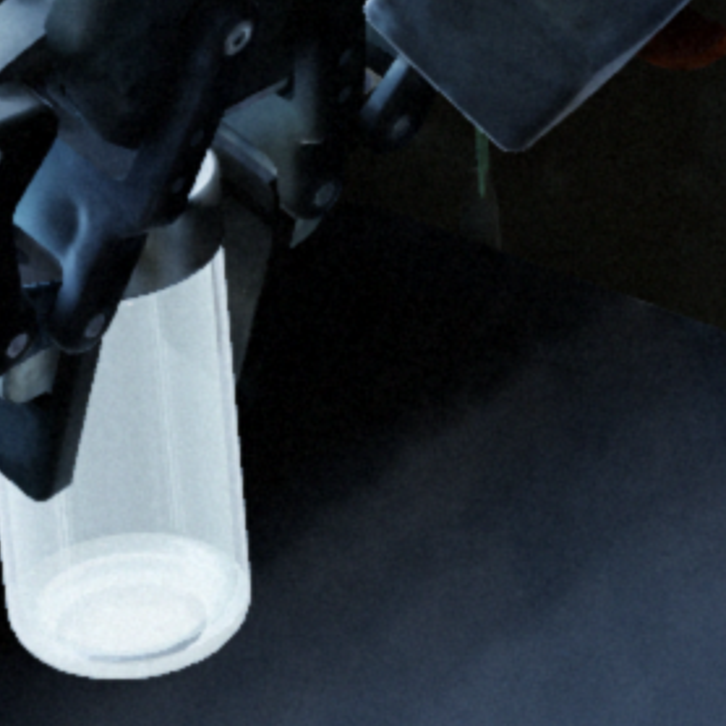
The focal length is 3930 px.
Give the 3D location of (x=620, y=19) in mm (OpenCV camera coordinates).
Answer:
(32, -42, 486)

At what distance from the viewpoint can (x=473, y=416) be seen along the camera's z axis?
0.89 meters

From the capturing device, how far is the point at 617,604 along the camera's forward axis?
818mm

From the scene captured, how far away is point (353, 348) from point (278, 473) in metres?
0.06

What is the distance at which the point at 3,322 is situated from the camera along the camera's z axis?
1.960 ft

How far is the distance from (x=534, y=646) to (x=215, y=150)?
0.609 ft

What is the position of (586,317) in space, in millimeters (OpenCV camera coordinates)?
(52, -11, 923)

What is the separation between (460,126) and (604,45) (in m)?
0.55

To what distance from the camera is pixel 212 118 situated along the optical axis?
1.970ft

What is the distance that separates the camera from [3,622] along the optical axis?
825mm

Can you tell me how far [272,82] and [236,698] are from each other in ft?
0.68

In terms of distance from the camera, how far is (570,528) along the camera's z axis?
33.23 inches

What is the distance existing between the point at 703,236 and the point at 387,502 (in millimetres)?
308

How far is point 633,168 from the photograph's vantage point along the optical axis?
1.10m

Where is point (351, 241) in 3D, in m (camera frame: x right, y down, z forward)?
(-0.003, -0.030, 0.962)

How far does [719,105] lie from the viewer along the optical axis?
3.706 ft

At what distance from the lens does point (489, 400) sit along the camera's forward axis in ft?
2.93

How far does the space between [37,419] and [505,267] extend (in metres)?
0.32
